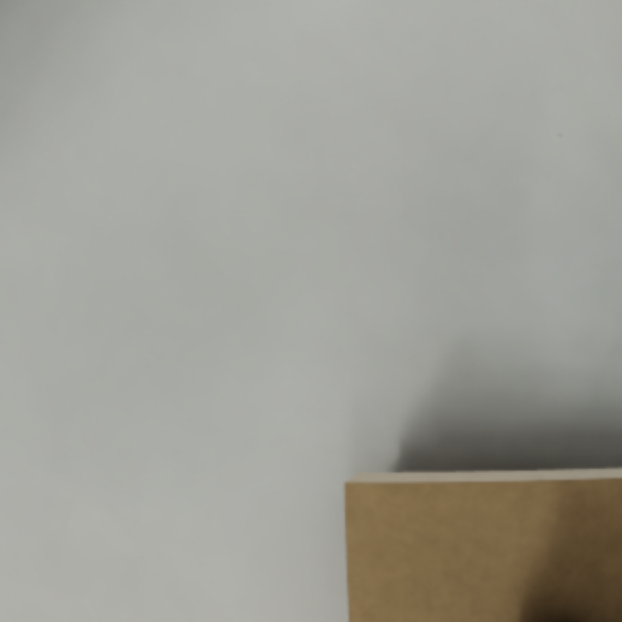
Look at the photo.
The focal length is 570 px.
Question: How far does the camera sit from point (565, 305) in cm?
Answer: 23.4 centimeters

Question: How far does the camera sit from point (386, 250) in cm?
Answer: 25.5 centimeters

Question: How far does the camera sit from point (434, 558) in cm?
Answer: 16.6 centimeters

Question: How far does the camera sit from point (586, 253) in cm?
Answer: 23.7 centimeters

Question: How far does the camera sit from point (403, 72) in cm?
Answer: 27.2 centimeters

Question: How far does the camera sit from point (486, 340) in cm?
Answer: 23.8 centimeters

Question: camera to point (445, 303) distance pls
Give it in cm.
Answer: 24.5 centimeters

